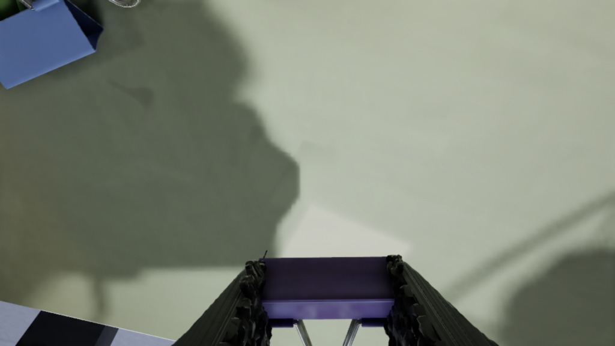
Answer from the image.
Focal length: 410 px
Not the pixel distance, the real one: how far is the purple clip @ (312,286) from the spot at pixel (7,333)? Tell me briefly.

About 162.7 cm apart.

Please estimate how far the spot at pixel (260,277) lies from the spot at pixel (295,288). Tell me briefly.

Just about 0.8 cm.

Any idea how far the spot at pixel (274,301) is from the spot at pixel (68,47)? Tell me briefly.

About 9.3 cm, straight-line.

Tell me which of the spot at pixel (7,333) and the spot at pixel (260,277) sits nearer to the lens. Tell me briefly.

Going with the spot at pixel (260,277).

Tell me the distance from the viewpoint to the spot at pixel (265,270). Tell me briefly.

Roughly 9.5 cm.

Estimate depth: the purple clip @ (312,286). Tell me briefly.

About 9.1 cm.

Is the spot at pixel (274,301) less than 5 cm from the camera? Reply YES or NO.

NO

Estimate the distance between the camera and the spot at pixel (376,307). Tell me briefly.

The depth is 9.2 cm.

